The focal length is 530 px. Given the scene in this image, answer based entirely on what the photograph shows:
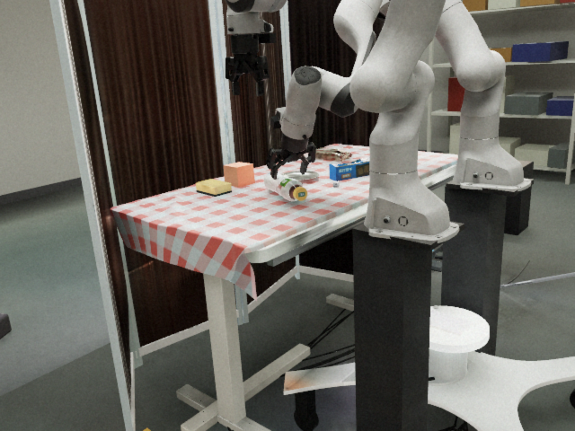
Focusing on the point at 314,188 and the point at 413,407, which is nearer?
the point at 413,407

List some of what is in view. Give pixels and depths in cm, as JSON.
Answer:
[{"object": "yellow sponge", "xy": [223, 188], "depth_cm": 167.0}, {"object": "blue cracker box", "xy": [350, 171], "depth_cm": 177.9}, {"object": "shiny snack bag", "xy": [341, 154], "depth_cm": 204.7}, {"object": "white bottle", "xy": [282, 187], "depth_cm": 154.9}]

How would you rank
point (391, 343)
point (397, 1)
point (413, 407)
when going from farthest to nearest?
point (413, 407) > point (391, 343) > point (397, 1)

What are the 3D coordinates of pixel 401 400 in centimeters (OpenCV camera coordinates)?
(28.4, 46.3, 132.3)

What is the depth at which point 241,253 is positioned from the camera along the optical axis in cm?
122.7

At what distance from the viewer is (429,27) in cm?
108.4

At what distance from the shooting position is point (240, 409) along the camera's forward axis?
5.478 feet

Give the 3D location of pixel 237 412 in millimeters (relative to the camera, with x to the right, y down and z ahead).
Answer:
(-156, 619, 1662)

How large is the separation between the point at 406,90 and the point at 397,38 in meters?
0.108

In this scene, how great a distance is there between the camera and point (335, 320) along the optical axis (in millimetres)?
2330

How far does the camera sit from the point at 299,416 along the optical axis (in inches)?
64.84

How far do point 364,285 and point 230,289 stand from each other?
43.5 cm

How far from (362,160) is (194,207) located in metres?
0.616

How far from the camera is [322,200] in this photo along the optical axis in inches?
61.17

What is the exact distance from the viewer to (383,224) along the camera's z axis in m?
1.225

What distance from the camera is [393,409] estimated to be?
4.424 feet

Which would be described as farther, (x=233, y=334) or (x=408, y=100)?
(x=233, y=334)

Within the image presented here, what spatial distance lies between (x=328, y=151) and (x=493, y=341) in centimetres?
91.6
